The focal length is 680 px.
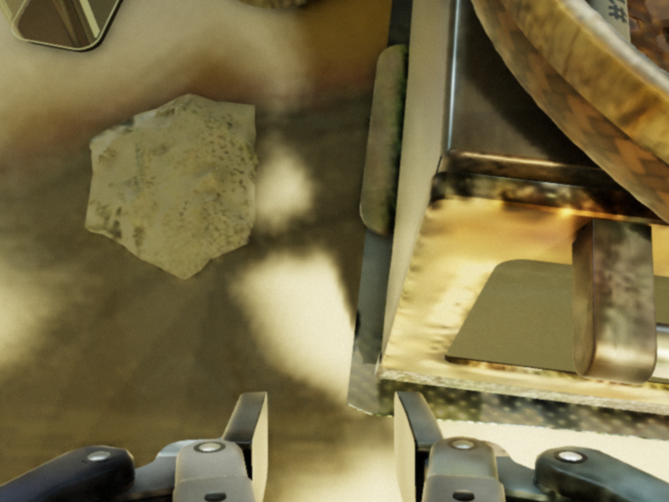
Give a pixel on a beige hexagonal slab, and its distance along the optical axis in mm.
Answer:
[206,155], 482 mm

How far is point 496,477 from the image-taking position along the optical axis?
115 mm

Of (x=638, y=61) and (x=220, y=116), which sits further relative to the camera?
(x=220, y=116)

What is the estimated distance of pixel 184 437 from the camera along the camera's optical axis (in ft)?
1.34

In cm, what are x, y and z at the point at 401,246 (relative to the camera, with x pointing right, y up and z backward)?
(3.3, 0.2, -33.4)

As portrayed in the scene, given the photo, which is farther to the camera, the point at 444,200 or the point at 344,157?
the point at 344,157

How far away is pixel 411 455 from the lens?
140 mm

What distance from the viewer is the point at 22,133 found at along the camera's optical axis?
49.9 centimetres

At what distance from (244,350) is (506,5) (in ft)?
1.03

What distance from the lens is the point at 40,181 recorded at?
48.2 cm

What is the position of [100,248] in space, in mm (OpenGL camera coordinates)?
(-159, 2, -460)

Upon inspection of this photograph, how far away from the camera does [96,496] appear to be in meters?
0.11

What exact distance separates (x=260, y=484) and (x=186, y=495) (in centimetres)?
5.8

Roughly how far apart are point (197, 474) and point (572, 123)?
0.11 metres

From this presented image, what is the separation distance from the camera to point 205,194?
46.9 cm

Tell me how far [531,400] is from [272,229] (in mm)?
201

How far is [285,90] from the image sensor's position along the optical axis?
0.52 meters

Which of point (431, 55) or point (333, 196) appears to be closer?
point (431, 55)
